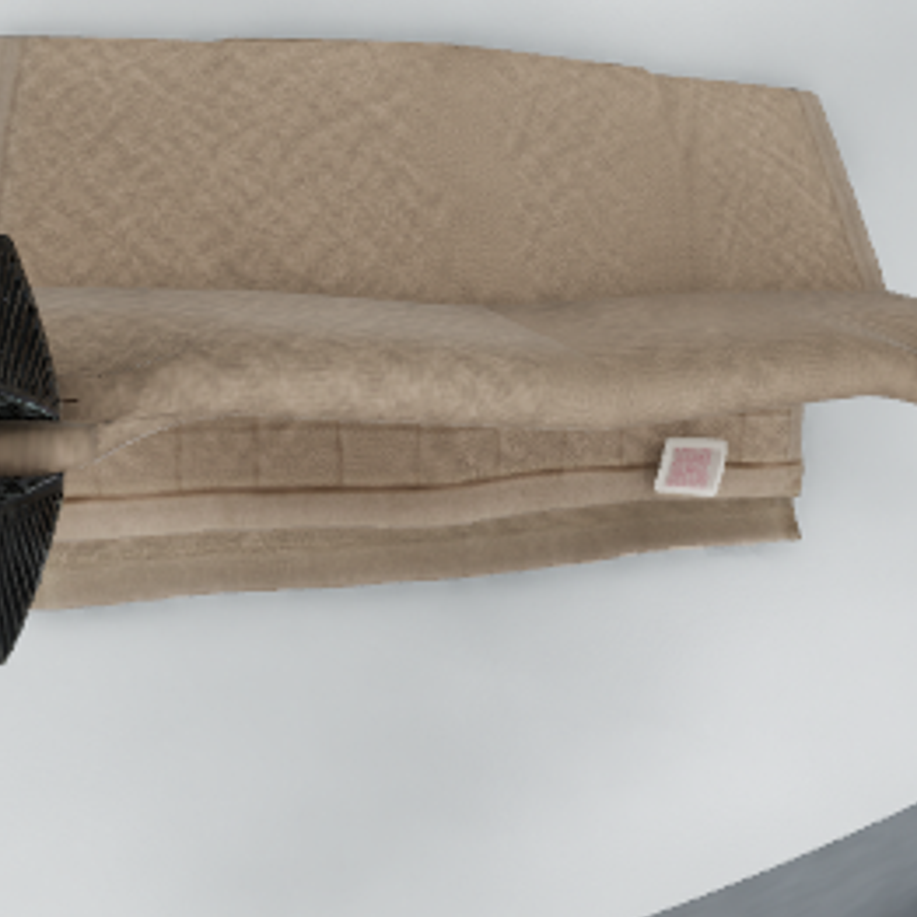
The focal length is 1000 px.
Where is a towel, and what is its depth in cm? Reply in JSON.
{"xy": [691, 260], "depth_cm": 35.4}
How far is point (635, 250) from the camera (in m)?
0.348
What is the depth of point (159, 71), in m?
0.317
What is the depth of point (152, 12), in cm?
32.6
